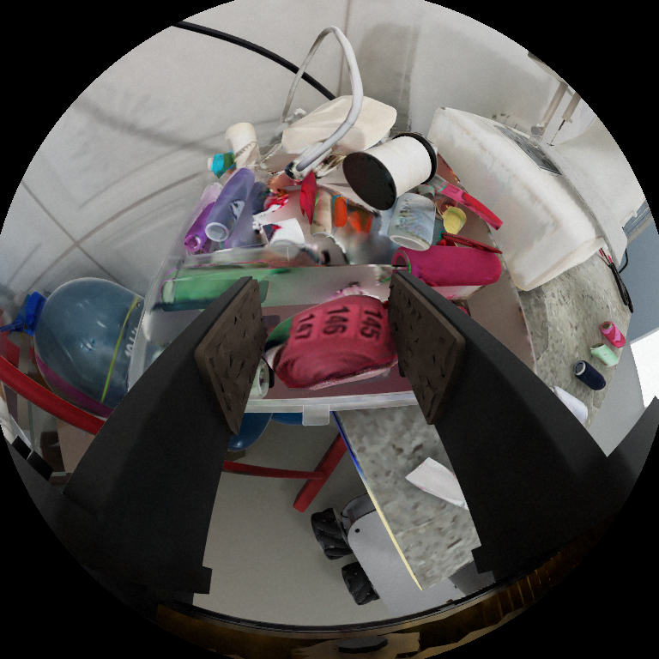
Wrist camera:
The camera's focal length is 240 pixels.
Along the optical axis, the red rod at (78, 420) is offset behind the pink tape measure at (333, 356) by 6.0 centimetres.
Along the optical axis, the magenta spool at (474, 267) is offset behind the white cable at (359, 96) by 3.8 centimetres.
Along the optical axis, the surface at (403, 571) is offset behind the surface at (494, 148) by 26.9 centimetres.
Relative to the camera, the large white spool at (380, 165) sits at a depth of 7.3 centimetres.
